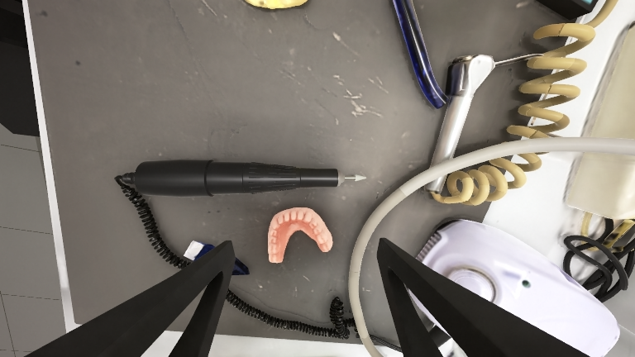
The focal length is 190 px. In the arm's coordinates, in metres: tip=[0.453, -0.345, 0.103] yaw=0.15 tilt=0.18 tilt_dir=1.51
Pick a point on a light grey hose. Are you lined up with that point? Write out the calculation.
Light grey hose: at (497, 150)
Going straight down, the gripper lands at: (304, 196)
Error right in the picture ≈ 0.146 m
Error up in the picture ≈ 0.046 m
Picture right, in the arm's axes = (cos(yaw), sin(yaw)) = (cos(0.15), sin(0.15)) = (0.989, 0.149)
Picture up, in the arm's axes = (-sin(yaw), cos(yaw)) = (-0.149, 0.989)
Move = error right × picture right + error up × picture up = 0.146 × (0.989, 0.149) + 0.046 × (-0.149, 0.989) = (0.138, 0.067) m
Goal = tip + move = (0.453, -0.345) + (0.138, 0.067) = (0.591, -0.278) m
Distance to move = √(0.138² + 0.067²) = 0.153 m
Lined up (within 0.02 m)? 0.153 ≥ 0.02, so no
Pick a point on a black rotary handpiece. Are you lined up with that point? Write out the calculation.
Black rotary handpiece: at (192, 179)
Going straight down, the gripper lands at: (304, 196)
Error right in the picture ≈ -0.081 m
Error up in the picture ≈ 0.025 m
Picture right, in the arm's axes = (cos(yaw), sin(yaw)) = (cos(0.15), sin(0.15)) = (0.989, 0.149)
Picture up, in the arm's axes = (-sin(yaw), cos(yaw)) = (-0.149, 0.989)
Move = error right × picture right + error up × picture up = -0.081 × (0.989, 0.149) + 0.025 × (-0.149, 0.989) = (-0.084, 0.013) m
Goal = tip + move = (0.453, -0.345) + (-0.084, 0.013) = (0.369, -0.332) m
Distance to move = √((-0.084)² + 0.013²) = 0.085 m
Lined up (within 0.02 m)? 0.085 ≥ 0.02, so no
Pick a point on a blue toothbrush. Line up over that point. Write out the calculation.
Blue toothbrush: at (422, 69)
Going straight down, the gripper lands at: (304, 196)
Error right in the picture ≈ 0.091 m
Error up in the picture ≈ 0.106 m
Picture right, in the arm's axes = (cos(yaw), sin(yaw)) = (cos(0.15), sin(0.15)) = (0.989, 0.149)
Picture up, in the arm's axes = (-sin(yaw), cos(yaw)) = (-0.149, 0.989)
Move = error right × picture right + error up × picture up = 0.091 × (0.989, 0.149) + 0.106 × (-0.149, 0.989) = (0.074, 0.118) m
Goal = tip + move = (0.453, -0.345) + (0.074, 0.118) = (0.527, -0.227) m
Distance to move = √(0.074² + 0.118²) = 0.139 m
Already lined up (within 0.02 m)? 0.139 ≥ 0.02, so no
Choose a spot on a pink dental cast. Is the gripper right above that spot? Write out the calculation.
Pink dental cast: at (280, 220)
Going straight down, the gripper lands at: (304, 196)
Error right in the picture ≈ -0.020 m
Error up in the picture ≈ -0.013 m
Picture right, in the arm's axes = (cos(yaw), sin(yaw)) = (cos(0.15), sin(0.15)) = (0.989, 0.149)
Picture up, in the arm's axes = (-sin(yaw), cos(yaw)) = (-0.149, 0.989)
Move = error right × picture right + error up × picture up = -0.020 × (0.989, 0.149) + (-0.013) × (-0.149, 0.989) = (-0.018, -0.016) m
Goal = tip + move = (0.453, -0.345) + (-0.018, -0.016) = (0.435, -0.361) m
Distance to move = √((-0.018)² + (-0.016)²) = 0.024 m
Lined up (within 0.02 m)? 0.024 ≥ 0.02, so no
